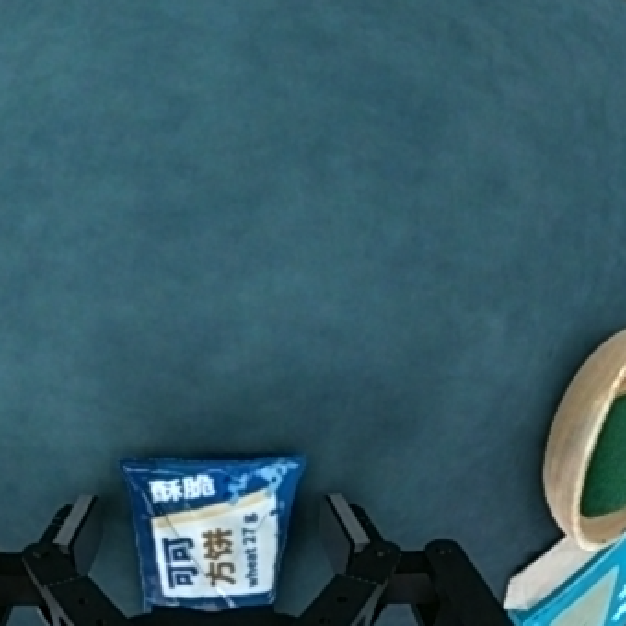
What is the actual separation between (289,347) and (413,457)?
0.250 ft

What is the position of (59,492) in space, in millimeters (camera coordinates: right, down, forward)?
(-95, 80, 141)

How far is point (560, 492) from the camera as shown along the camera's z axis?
0.164m

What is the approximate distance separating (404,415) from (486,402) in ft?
0.141

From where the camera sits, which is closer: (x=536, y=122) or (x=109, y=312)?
(x=109, y=312)

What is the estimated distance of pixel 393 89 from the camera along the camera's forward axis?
0.516ft

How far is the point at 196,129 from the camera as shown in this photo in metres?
0.139

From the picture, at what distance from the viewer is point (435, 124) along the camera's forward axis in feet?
0.537

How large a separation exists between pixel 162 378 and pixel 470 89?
7.07 inches

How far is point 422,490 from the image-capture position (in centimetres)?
17.9

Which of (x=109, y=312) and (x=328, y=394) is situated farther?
(x=328, y=394)

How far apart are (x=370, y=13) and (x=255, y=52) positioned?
0.059 meters

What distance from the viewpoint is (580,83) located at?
0.187 m

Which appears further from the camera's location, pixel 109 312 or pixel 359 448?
pixel 359 448

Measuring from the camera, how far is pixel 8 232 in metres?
0.126

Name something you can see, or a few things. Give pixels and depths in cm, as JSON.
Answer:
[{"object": "blue snack packet", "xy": [212, 564], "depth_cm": 14.0}]

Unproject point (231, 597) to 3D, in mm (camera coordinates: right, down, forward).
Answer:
(-24, 118, 145)

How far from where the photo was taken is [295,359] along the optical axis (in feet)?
0.517
